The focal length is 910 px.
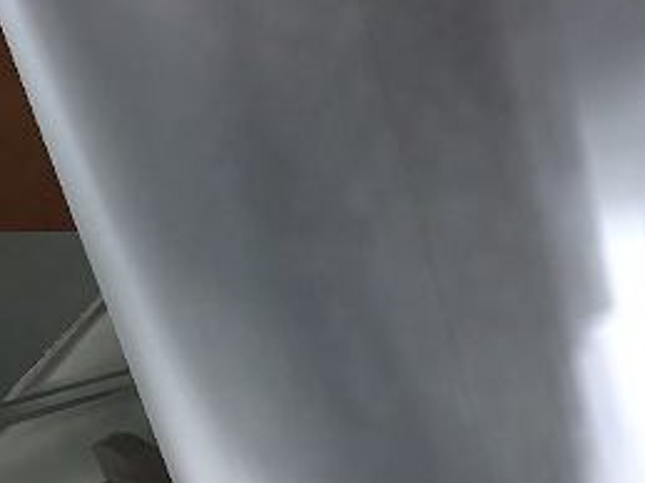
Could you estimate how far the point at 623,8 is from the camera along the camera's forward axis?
0.418 ft

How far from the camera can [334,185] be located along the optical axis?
5.41 inches

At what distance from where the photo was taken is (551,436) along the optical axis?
14.2 centimetres

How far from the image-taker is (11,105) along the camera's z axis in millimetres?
398

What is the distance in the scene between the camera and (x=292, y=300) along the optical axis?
0.485 ft

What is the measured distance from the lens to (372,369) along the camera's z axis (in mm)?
146

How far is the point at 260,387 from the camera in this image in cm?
15.9

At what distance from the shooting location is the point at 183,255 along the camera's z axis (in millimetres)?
158
